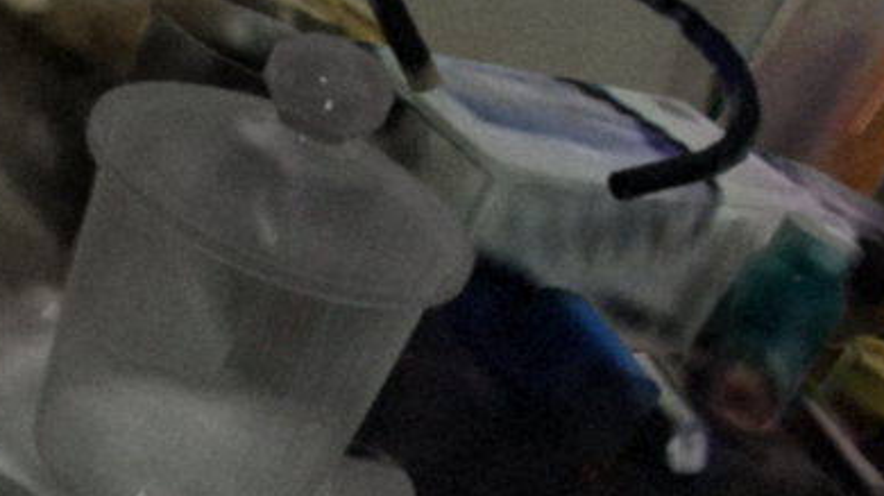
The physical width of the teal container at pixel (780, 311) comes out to 1.3 inches.
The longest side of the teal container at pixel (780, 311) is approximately 2.6 inches.
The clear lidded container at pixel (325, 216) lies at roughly 12.7 inches from the camera.
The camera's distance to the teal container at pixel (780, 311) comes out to 19.1 inches.
